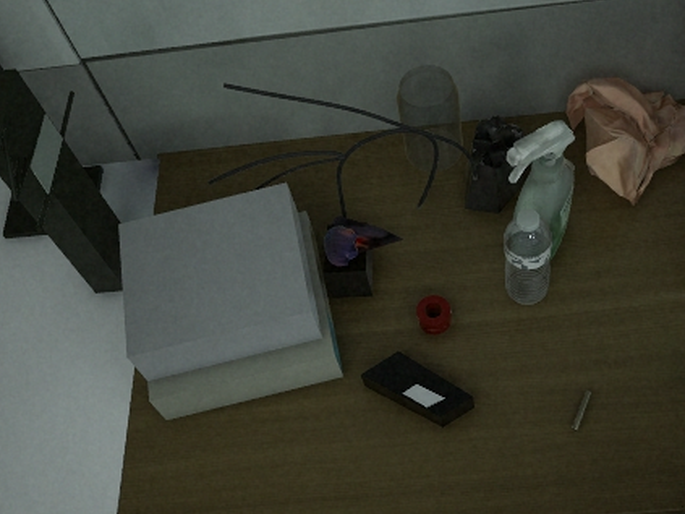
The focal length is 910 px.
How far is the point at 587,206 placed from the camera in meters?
1.362

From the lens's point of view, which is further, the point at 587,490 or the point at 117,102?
the point at 117,102

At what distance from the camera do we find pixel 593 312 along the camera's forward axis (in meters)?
1.273

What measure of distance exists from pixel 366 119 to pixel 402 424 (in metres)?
0.512

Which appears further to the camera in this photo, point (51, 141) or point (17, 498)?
point (17, 498)

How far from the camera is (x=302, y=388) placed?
128.7 cm

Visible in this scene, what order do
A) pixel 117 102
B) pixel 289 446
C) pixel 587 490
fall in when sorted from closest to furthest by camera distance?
pixel 587 490 < pixel 289 446 < pixel 117 102

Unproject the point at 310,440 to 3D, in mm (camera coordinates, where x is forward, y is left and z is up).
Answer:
(1246, 44, -249)

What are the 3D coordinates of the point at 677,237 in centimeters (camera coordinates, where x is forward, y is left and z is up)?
(131.1, -48.7, 2.8)

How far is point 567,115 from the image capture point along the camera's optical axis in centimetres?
140.3

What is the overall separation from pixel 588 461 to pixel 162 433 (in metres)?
0.581

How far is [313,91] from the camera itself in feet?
4.661

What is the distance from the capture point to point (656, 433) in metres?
1.171

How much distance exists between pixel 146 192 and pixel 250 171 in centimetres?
17.5

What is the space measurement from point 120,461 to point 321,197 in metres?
0.498

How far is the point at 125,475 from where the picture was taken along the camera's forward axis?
126.4 centimetres

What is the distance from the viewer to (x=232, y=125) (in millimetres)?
1491

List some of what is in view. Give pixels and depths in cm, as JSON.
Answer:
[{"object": "dark rectangular post", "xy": [49, 169], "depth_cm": 118.4}, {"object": "peach cloth", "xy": [667, 135], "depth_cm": 133.9}, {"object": "black box", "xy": [397, 372], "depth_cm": 123.2}, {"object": "white boxes", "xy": [170, 269], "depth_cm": 124.4}, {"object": "water bottle", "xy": [535, 276], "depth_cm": 122.3}]
